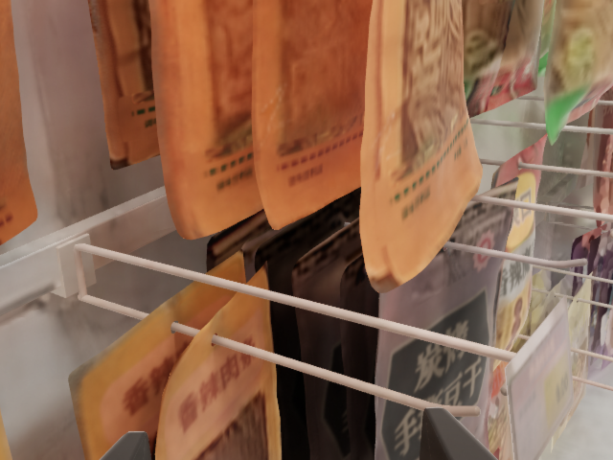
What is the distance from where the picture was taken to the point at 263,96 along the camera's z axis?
36.1 cm

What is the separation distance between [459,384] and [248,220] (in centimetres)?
19.7

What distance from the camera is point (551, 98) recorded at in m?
0.454

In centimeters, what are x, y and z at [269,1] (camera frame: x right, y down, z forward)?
(-1.6, -10.2, 34.5)

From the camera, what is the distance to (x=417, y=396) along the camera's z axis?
20.87 inches

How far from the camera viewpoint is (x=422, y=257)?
36.3 centimetres

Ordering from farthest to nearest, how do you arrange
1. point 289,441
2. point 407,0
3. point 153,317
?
point 289,441, point 153,317, point 407,0

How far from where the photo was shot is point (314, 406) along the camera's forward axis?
1.708ft

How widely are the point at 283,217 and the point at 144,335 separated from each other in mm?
100

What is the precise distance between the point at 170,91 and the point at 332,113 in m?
0.083

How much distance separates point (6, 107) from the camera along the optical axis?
38.7 centimetres

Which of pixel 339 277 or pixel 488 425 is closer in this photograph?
pixel 339 277

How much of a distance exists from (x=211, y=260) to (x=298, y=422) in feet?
0.447

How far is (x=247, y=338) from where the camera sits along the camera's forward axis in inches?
17.82

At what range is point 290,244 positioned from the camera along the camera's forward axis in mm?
506

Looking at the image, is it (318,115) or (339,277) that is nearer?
(318,115)

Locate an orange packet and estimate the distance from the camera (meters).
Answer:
[404,150], 0.345 meters

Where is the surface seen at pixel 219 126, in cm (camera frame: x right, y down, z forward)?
(-4.5, -5.4, 40.6)
